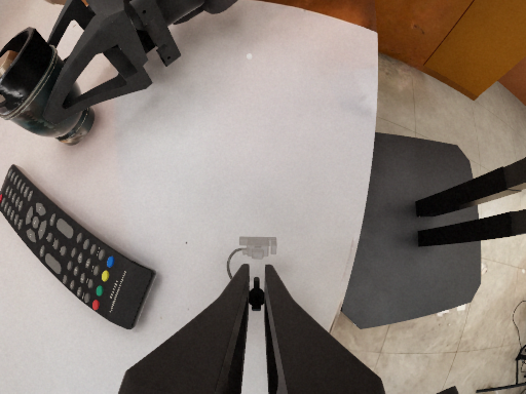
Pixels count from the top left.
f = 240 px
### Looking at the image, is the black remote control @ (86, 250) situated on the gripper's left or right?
left

